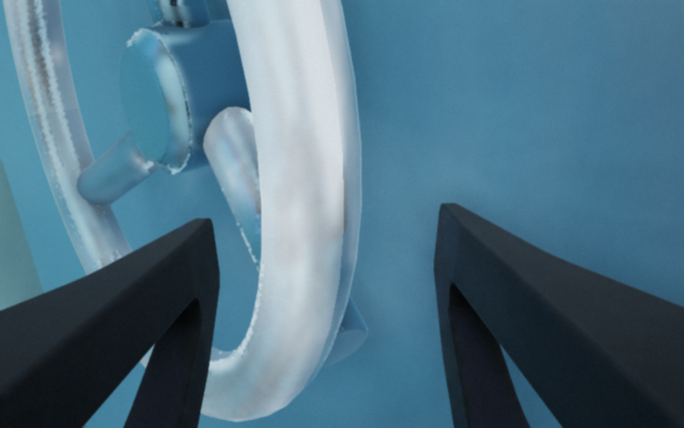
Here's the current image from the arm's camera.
How much lateral travel brings the tool tip in line with the shiny handwheel at (223, 116)? Reply in plain English.
Answer: Estimate: 29 mm to the left.
is the point at (29, 50) more right than the gripper fingers
Answer: No.
Is the point at (260, 0) left or right of the gripper, and by how much? Reply in plain English.
Answer: Something like 10 mm to the left.
How far is the shiny handwheel at (223, 116) beyond where the jaws currently end, along the gripper axis? Reply in plain English.
Answer: The shiny handwheel at (223, 116): 61 mm.
My fingers vs the point at (277, 25): how far apart, left to right? Reply in plain English.
Answer: It's 7 mm to the left.
